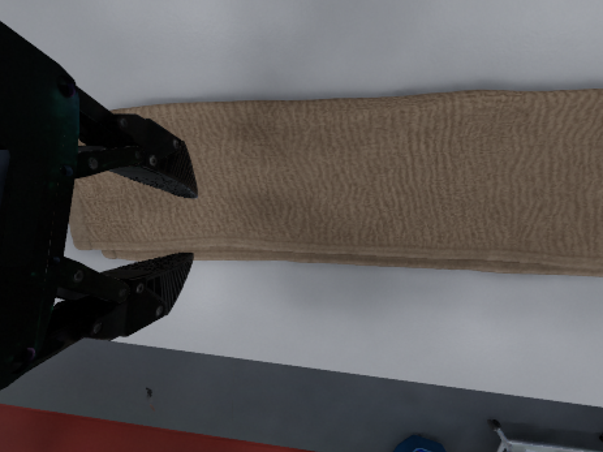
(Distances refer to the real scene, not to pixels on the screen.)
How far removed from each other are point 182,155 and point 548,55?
0.303m

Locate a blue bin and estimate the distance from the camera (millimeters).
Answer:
(417,440), 1525 millimeters

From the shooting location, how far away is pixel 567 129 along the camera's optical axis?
0.220 m

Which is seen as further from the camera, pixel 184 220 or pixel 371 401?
pixel 371 401

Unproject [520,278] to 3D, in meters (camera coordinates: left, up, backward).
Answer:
(-0.224, -0.049, -0.285)

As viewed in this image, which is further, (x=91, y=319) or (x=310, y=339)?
(x=310, y=339)

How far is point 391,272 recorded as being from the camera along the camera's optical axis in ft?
0.947

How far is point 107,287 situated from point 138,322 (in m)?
0.031

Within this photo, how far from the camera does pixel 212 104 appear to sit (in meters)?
0.216

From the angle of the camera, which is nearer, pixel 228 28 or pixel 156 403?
pixel 228 28

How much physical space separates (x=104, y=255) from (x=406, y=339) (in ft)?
1.200

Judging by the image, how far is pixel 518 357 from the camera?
0.322 m

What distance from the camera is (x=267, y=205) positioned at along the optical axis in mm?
253

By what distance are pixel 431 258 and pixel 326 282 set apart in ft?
0.364

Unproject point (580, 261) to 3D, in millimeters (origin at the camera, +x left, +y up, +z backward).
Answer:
(-264, -29, -265)

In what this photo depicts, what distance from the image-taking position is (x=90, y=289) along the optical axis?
0.299ft

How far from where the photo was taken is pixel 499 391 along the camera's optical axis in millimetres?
341

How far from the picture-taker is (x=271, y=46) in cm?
21.0
